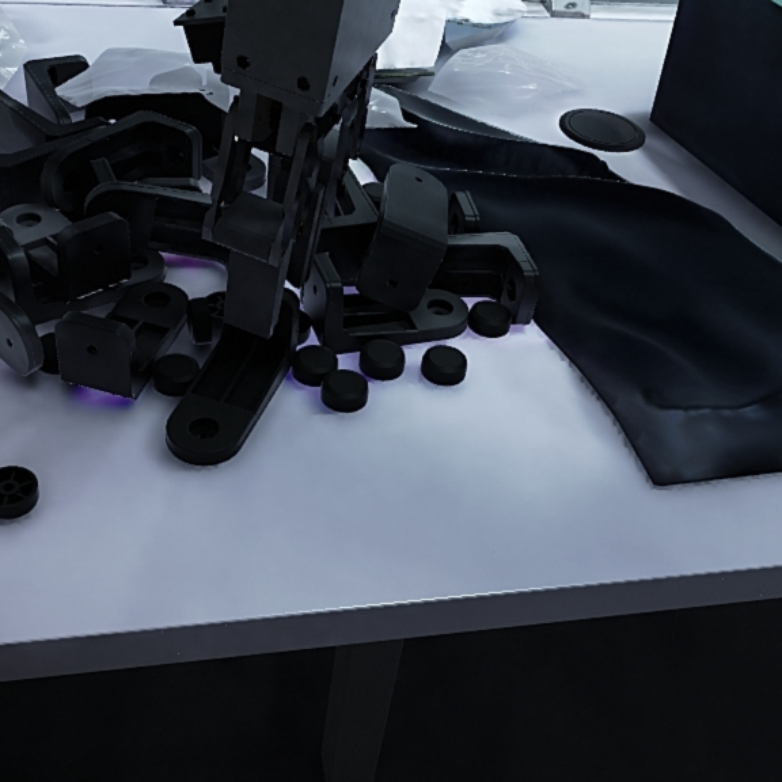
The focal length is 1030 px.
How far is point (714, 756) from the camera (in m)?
1.197
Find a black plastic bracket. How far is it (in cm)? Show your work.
Pixel: (250, 382)
Edge pixels: (188, 462), (291, 289)
Size in the image = sqrt((291 - 188)**2 + (462 - 289)**2) = 201 px
Physical size ~ 9.5 cm
Depth = focal length * physical size / size in the image = 1030 * 9.5 / 201 = 48.7 cm
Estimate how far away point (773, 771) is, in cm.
119.0
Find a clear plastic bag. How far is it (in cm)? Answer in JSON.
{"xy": [493, 87], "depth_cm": 73.7}
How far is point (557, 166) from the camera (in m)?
0.668
